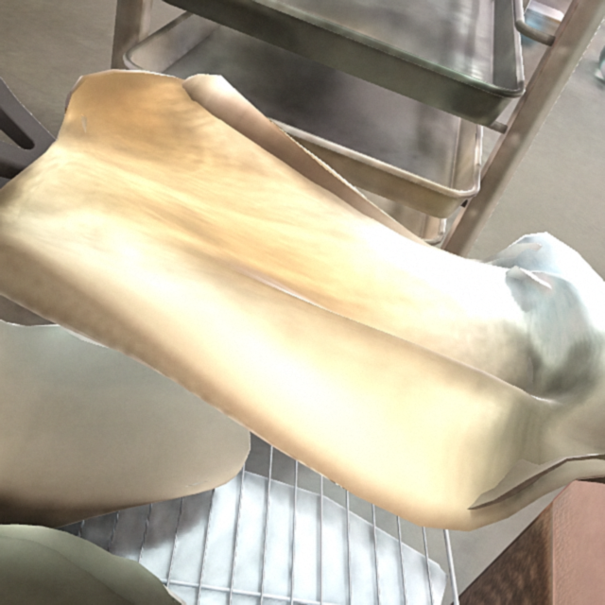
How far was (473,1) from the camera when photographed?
1.04 meters

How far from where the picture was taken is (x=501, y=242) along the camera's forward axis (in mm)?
1617

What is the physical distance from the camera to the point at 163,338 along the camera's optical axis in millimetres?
201

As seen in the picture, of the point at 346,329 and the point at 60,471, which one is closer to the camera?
the point at 346,329

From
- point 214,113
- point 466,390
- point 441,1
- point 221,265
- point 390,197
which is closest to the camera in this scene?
point 221,265

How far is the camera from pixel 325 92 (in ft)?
2.78

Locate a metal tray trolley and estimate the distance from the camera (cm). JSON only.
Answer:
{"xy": [554, 60], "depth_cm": 62.1}

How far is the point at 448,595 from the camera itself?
2.861ft

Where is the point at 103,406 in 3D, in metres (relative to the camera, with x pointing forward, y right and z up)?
(0.528, -0.162, -0.084)

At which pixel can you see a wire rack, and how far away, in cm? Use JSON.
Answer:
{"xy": [230, 590], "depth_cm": 50.7}

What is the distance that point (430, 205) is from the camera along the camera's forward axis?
68.1 centimetres

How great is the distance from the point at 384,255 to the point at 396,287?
20 mm

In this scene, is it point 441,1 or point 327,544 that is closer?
point 327,544

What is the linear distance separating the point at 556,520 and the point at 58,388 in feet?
1.43

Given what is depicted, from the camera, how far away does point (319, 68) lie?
2.964 feet

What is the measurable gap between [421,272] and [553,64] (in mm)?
432

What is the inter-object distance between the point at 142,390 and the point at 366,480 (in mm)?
363

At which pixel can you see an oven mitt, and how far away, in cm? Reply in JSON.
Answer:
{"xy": [390, 378], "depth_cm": 22.9}

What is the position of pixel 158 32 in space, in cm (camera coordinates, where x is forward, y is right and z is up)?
(73.6, -16.3, 30.6)

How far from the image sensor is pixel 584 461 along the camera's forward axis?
210 millimetres
